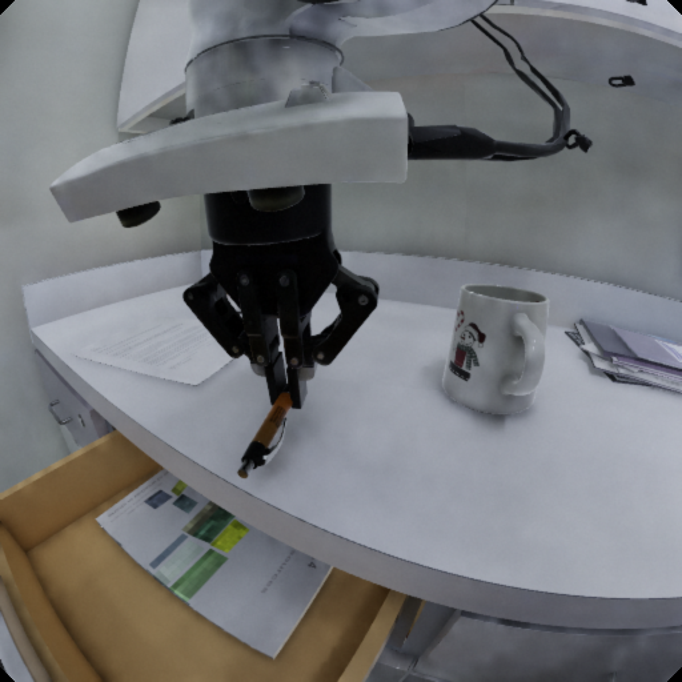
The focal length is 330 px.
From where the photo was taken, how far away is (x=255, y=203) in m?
0.098

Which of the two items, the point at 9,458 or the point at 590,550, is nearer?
the point at 590,550

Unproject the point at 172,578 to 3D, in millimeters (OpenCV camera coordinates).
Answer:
(-166, 234, 229)

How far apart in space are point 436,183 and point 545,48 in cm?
37.2

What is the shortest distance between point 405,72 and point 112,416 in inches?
31.74

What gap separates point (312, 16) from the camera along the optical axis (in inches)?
3.69

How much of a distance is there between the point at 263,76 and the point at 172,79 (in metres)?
0.624

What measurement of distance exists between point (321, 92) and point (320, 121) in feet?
0.069

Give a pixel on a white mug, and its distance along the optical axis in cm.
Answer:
(500, 365), 25.4 cm

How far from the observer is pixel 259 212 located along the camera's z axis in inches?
5.64

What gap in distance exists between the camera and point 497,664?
0.452 ft

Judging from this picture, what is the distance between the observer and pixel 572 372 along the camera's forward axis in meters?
0.351

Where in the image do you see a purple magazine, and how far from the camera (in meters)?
(645,352), 0.325 meters

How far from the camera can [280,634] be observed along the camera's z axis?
0.193m

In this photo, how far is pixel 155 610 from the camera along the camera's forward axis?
0.647 ft

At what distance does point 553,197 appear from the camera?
0.502 m

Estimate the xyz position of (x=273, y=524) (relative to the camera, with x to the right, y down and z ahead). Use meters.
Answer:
(-0.043, 0.118, 0.183)

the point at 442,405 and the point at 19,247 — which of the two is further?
the point at 19,247

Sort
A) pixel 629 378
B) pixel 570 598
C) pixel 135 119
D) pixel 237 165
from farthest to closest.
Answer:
pixel 135 119
pixel 629 378
pixel 570 598
pixel 237 165
